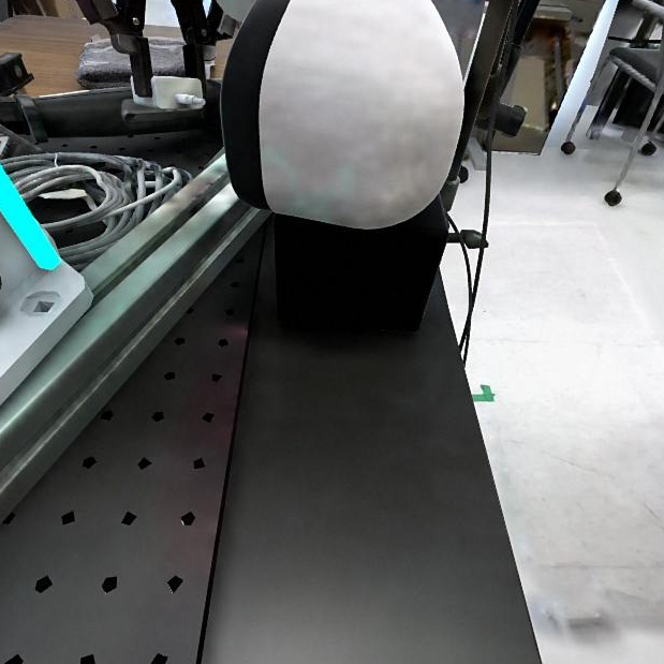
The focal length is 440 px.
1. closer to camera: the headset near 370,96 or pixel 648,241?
the headset near 370,96
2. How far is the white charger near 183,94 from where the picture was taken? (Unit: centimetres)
32.4 cm
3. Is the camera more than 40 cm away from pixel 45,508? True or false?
false
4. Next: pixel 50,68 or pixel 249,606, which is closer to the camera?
pixel 249,606
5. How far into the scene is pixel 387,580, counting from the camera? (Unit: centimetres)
19.2 cm
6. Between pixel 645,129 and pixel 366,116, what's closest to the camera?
pixel 366,116
